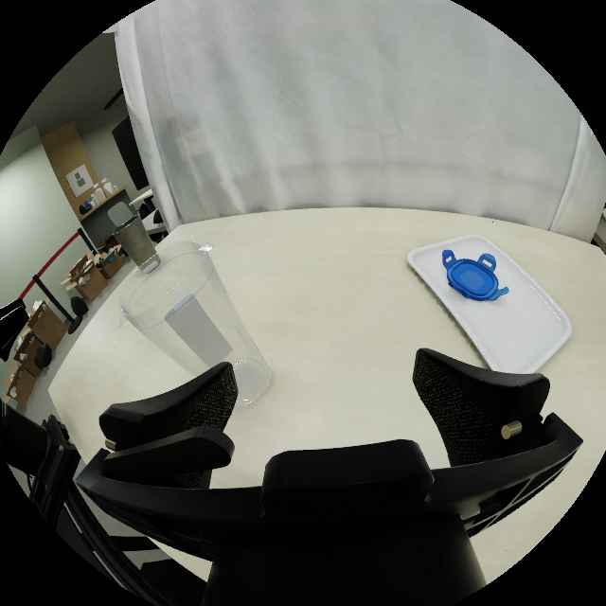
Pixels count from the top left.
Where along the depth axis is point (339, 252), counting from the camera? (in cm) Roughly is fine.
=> Close to 39cm.
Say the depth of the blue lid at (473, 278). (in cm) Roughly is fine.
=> Approximately 28cm.
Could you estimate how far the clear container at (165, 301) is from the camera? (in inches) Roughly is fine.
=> Its depth is about 5in.
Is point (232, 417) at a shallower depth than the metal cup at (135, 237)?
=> Yes.
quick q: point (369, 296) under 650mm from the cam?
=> Yes.
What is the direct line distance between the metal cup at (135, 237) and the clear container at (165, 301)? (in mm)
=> About 485mm.
